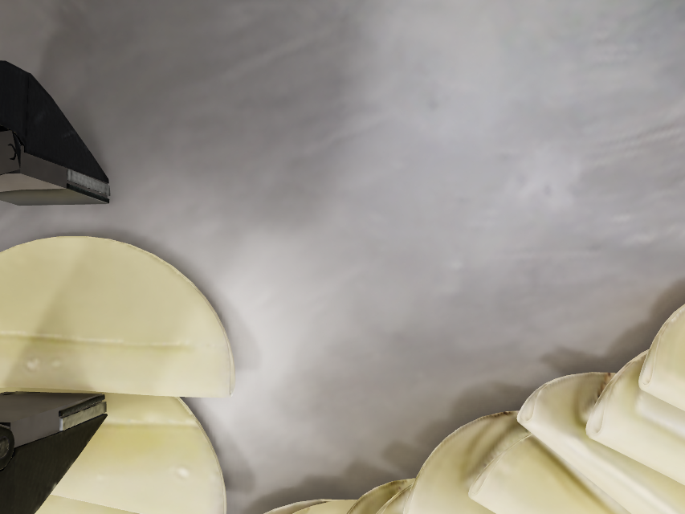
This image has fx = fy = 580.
1. Pixel (33, 401) — depth, in m?
0.140 m
2. How much more distant from the viewpoint is pixel (96, 372) than pixel (21, 453), in m?
0.029 m
3. Give the 3D distance separating pixel (56, 156) and the dumpling located at (50, 305). (in m)
0.041 m
4. In this picture, how far from the camera is the dumpling located at (50, 305), in m?
0.151 m
5. what depth is pixel (512, 472) at
(in m)
0.130 m
6. Along the viewing direction, how far away is pixel (515, 452), in m?
0.133 m
7. Please compute the straight-line distance between pixel (512, 472) and pixel (515, 452). (in m)
0.005 m
8. please estimate depth for pixel (56, 156)
(in m)
0.133 m
